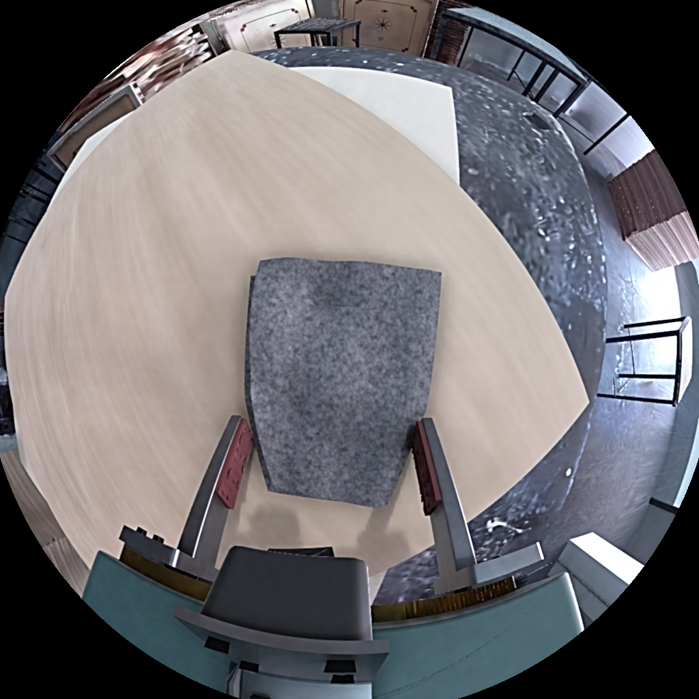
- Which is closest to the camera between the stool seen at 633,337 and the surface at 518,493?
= surface at 518,493
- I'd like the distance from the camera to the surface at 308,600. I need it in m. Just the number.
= 0.022
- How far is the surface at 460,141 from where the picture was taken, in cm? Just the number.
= 22.5
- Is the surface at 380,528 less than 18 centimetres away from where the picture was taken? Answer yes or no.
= Yes
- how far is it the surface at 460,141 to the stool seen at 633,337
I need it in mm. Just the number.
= 1672
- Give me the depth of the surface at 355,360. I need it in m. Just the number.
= 0.114
